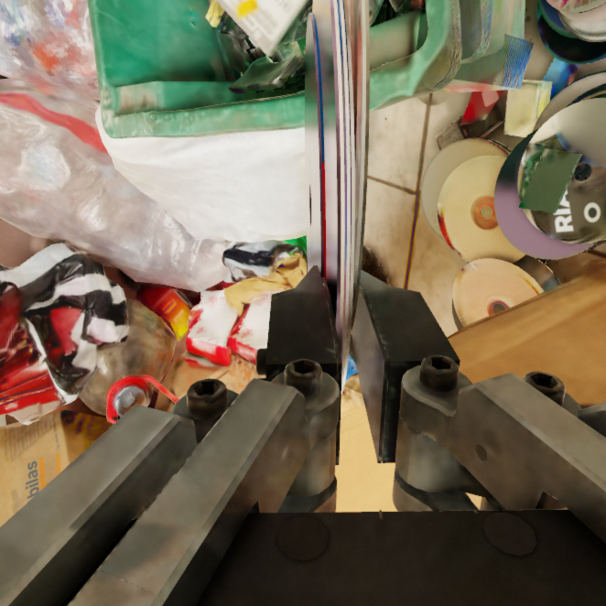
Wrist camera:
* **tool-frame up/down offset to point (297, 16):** 9.0 centimeters up
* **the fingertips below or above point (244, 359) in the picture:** above
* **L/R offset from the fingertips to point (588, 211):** 23.3 centimeters to the right
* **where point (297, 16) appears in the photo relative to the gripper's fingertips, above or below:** above
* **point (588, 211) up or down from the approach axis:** down
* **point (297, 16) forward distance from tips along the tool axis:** 25.4 centimeters
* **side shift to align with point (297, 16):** 0.6 centimeters to the left
